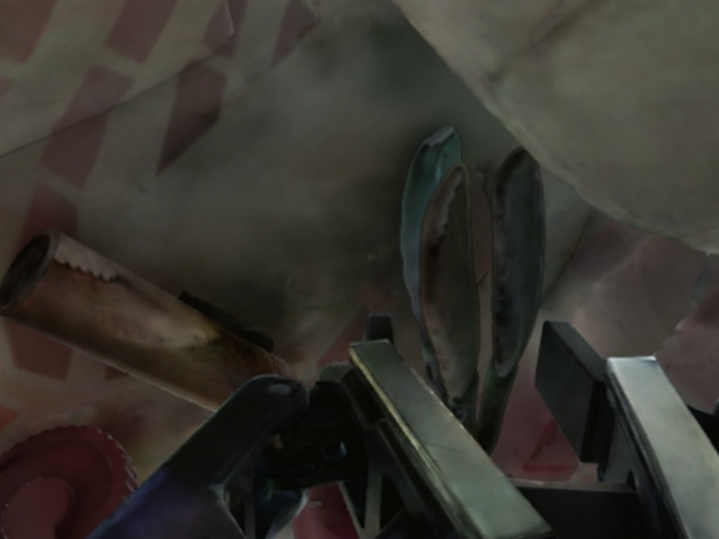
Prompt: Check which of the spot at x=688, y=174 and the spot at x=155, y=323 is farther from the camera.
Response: The spot at x=155, y=323

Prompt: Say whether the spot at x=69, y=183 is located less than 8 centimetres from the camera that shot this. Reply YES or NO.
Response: NO

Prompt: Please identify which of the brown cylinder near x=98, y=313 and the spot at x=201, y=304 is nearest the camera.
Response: The brown cylinder near x=98, y=313

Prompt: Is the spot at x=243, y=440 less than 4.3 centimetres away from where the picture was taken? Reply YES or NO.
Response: NO

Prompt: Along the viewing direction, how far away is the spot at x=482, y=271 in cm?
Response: 23.8 centimetres

